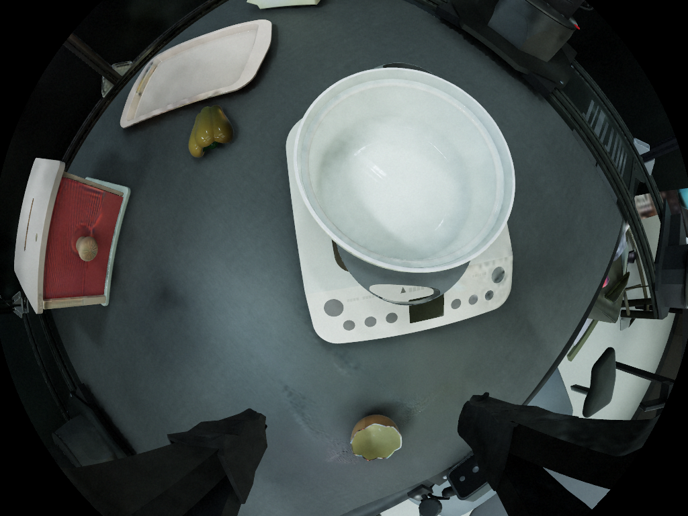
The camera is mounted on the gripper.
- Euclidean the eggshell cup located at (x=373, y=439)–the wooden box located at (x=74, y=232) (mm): 358
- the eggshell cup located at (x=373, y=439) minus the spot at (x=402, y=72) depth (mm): 71
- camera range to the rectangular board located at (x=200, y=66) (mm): 208
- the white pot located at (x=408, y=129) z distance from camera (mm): 155
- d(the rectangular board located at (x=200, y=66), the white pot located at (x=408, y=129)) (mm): 287
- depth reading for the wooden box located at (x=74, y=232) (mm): 136
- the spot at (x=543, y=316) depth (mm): 187
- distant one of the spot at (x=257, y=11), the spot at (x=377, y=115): spot at (x=257, y=11)
